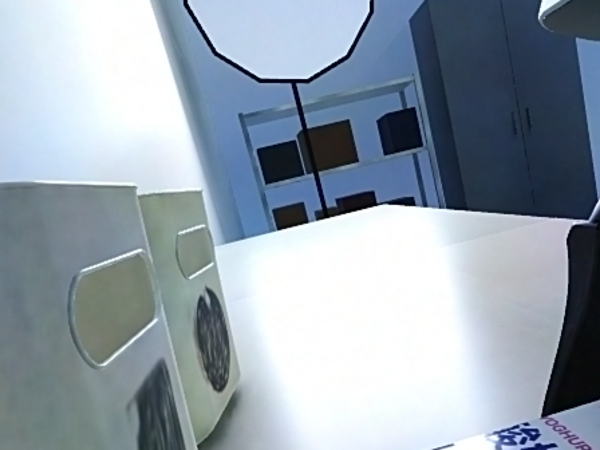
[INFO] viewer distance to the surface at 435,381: 31.8 centimeters
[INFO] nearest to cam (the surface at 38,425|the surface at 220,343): the surface at 38,425
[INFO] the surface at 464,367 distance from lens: 32.7 centimeters
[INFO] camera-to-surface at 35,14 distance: 101.3 centimeters
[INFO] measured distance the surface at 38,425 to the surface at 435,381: 24.1 centimeters
